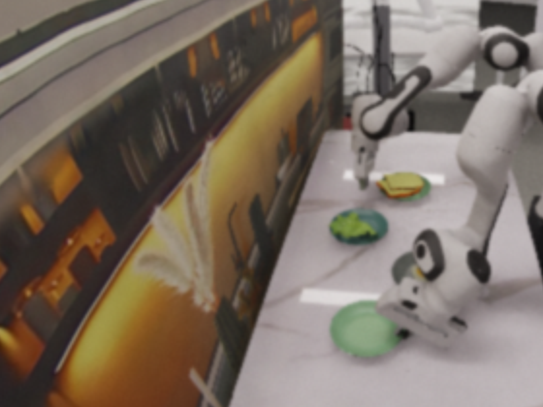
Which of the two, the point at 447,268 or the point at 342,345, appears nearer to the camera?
the point at 447,268

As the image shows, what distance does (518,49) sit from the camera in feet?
3.21

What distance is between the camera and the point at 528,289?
41.25 inches

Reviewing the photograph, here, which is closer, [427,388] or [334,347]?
[427,388]

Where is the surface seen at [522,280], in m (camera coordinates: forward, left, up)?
(1.079, -0.672, -0.206)

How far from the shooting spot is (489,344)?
942 millimetres

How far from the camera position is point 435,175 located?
154.8 centimetres

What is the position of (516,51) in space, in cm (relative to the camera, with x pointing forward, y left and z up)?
(98.0, -59.9, 39.5)

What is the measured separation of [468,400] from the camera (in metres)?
0.84

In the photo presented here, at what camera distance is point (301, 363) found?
39.58 inches

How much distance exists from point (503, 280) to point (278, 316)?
611 millimetres

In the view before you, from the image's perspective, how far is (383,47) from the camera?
263.5 centimetres

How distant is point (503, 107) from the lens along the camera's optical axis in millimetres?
719

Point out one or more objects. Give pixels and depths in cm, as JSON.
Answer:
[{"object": "teal plate", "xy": [381, 223], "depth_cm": 135.5}, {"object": "green plate", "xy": [357, 318], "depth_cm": 107.8}]

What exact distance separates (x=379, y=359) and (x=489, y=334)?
0.915 ft

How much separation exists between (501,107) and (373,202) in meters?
0.77

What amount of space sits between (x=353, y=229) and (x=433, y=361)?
0.50 meters

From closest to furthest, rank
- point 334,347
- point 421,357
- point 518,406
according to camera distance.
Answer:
1. point 518,406
2. point 421,357
3. point 334,347
